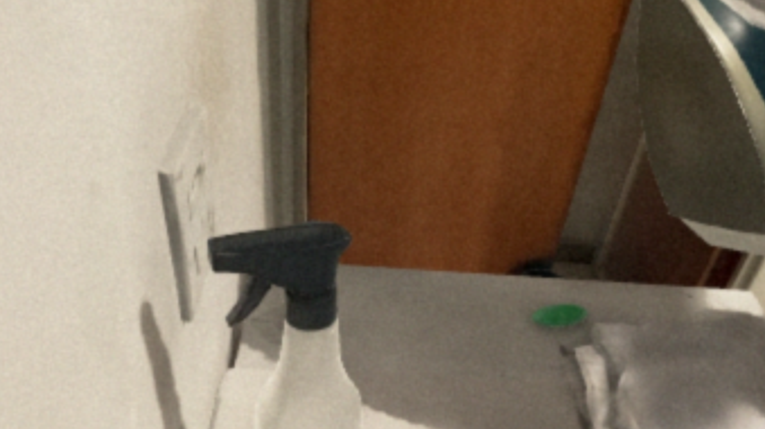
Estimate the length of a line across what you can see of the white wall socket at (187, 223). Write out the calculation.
Actual size: about 12.2 cm
Edges: (181, 124), (194, 313)
Apparent size = sqrt((194 - 181)^2 + (313 - 124)^2) = 189 px
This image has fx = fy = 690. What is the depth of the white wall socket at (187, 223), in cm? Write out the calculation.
Distance = focal length * actual size / apparent size = 690 * 12.2 / 189 = 44.5 cm
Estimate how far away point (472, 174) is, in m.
1.745
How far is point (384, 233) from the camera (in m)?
1.806
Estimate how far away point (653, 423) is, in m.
0.557
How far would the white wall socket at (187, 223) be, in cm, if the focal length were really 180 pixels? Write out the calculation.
Distance = focal length * actual size / apparent size = 180 * 12.2 / 189 = 11.6 cm
